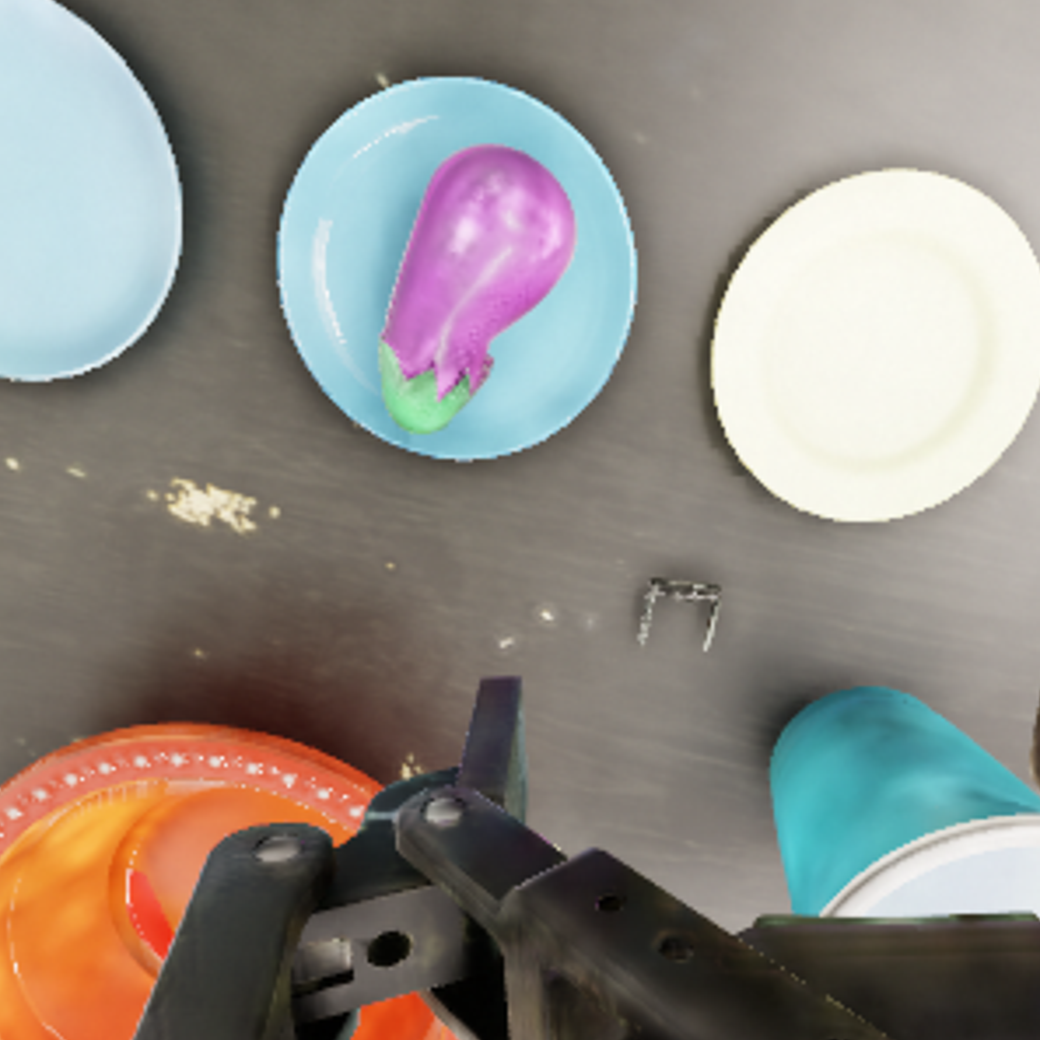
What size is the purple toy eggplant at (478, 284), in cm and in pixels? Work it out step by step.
True span: about 7.6 cm
Edges: (429, 433), (523, 151)
Apparent span = sqrt((523 - 429)^2 + (433 - 151)^2) = 297 px
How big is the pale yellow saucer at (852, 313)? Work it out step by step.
True span: about 9.5 cm
Edges: (766, 231), (994, 458)
Apparent span = sqrt((994 - 766)^2 + (458 - 231)^2) = 322 px
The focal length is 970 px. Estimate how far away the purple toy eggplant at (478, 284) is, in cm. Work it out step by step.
Distance = focal length * true span / apparent span = 970 * 7.6 / 297 = 24.8 cm
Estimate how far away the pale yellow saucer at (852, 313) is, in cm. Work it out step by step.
Distance = focal length * true span / apparent span = 970 * 9.5 / 322 = 28.6 cm
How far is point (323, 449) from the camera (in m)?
0.297
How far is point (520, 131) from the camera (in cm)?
26.0
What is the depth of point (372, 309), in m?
0.278
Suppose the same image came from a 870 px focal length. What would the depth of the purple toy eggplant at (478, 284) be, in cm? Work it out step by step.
Distance = focal length * true span / apparent span = 870 * 7.6 / 297 = 22.3 cm
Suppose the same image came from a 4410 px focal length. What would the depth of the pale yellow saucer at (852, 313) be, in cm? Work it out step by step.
Distance = focal length * true span / apparent span = 4410 * 9.5 / 322 = 130.1 cm
